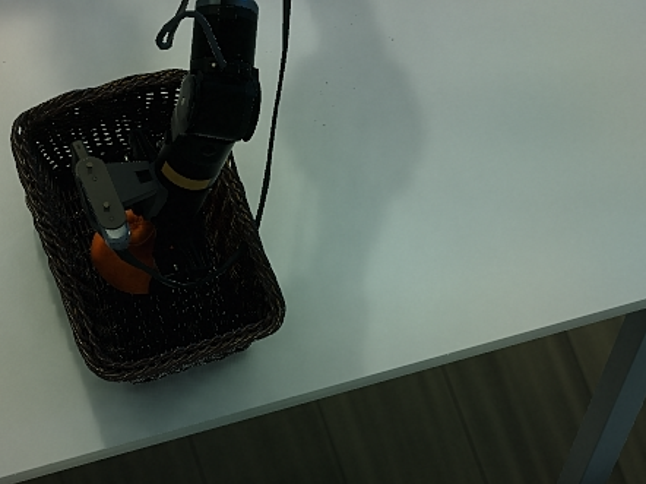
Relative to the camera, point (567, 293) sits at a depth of 9 ft.
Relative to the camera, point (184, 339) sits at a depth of 9 ft.
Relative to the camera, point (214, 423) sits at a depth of 9 ft.
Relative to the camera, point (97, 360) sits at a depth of 8 ft.
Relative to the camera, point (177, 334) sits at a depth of 9 ft.
